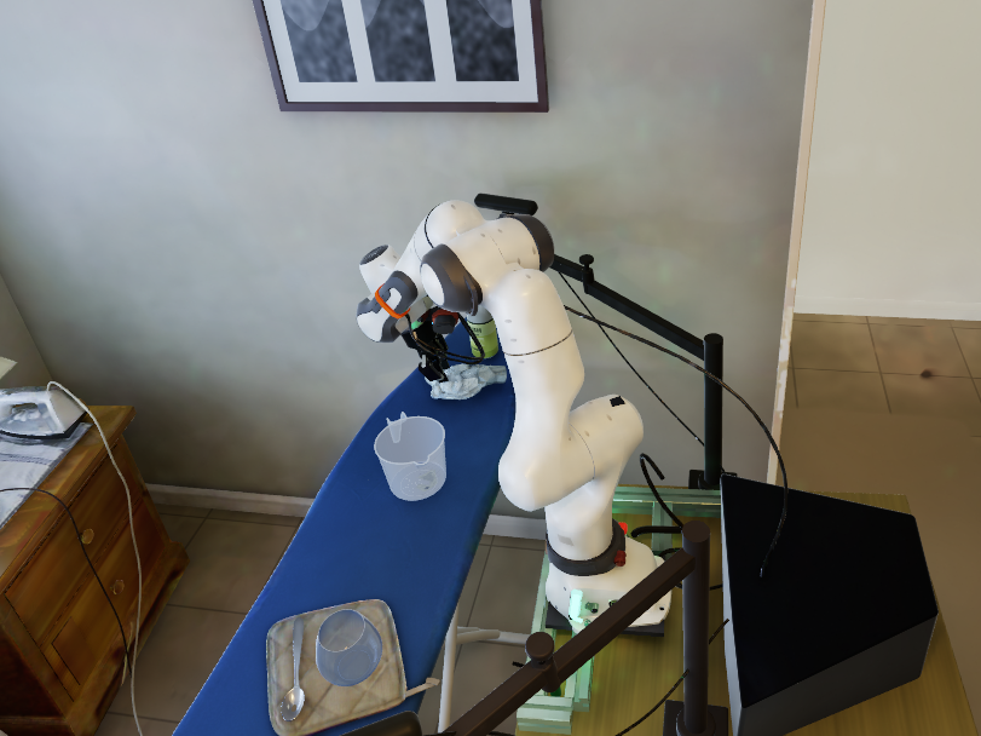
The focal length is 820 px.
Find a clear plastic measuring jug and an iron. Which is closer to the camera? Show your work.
Clear plastic measuring jug: at (404, 438), depth ≈ 163.3 cm
Iron: at (56, 406), depth ≈ 214.6 cm
Depths: 163.3 < 214.6
Closer to the camera: clear plastic measuring jug
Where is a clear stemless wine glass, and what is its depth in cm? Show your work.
Location: (351, 656)
Endpoints: (316, 647), (381, 647)
Size in pixels = 381 - 316 = 65 px
Real size ≈ 10.0 cm
Distance = focal length × real size / size in pixels = 820 × 10.0 / 65 = 126.2 cm
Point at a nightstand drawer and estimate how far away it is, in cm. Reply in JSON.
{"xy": [33, 586], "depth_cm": 196.0}
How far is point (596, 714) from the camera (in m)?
1.316
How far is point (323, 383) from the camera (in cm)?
241.7
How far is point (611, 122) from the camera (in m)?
1.840
